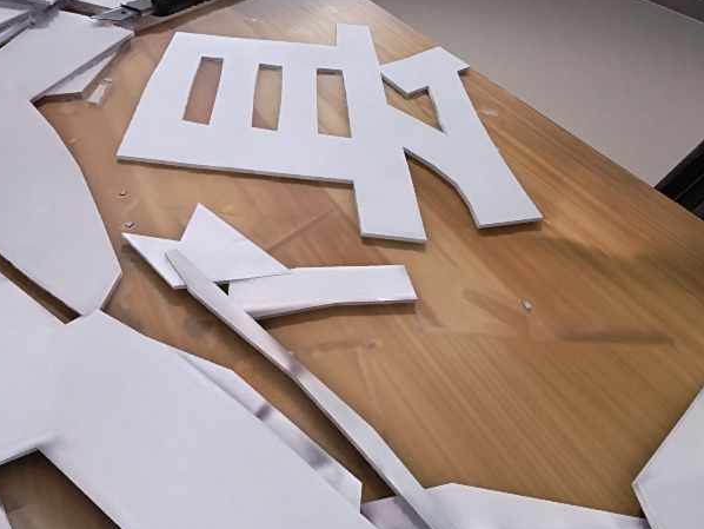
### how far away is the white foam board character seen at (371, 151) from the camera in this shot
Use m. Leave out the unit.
0.274

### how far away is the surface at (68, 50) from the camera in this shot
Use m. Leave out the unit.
0.260

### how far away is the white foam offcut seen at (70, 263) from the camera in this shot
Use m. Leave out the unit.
0.176

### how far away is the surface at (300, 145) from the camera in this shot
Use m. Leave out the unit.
0.263

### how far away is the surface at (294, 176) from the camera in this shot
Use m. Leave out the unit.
0.247

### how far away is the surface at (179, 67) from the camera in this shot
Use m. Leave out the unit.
0.285

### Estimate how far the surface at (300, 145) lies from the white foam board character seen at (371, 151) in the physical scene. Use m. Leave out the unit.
0.047

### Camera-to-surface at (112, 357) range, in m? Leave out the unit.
0.156

